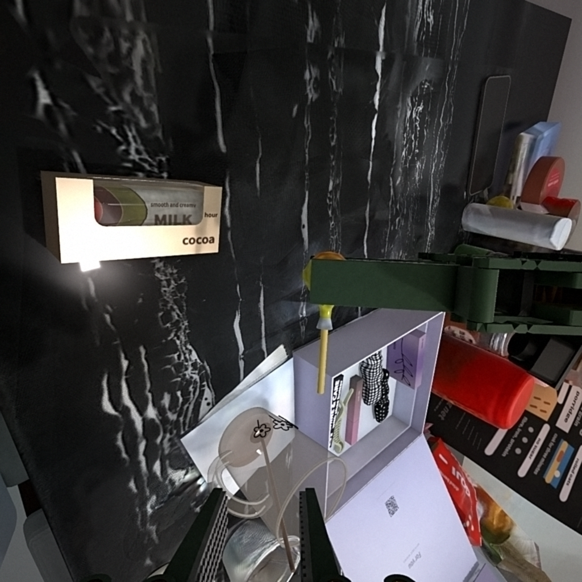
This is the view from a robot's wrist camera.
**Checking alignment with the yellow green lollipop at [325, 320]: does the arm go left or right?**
Should be right.

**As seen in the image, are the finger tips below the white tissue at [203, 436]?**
Yep.

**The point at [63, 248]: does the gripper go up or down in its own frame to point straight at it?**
Go up.

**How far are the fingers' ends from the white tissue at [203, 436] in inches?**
7.7 inches in a straight line.

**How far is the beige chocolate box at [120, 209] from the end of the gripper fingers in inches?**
7.2 inches from the fingertips.

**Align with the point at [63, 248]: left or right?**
It's left for the point at [63, 248].

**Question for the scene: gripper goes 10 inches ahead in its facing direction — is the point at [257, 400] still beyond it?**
nope

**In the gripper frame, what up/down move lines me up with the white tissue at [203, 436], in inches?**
It's 0.8 inches down.

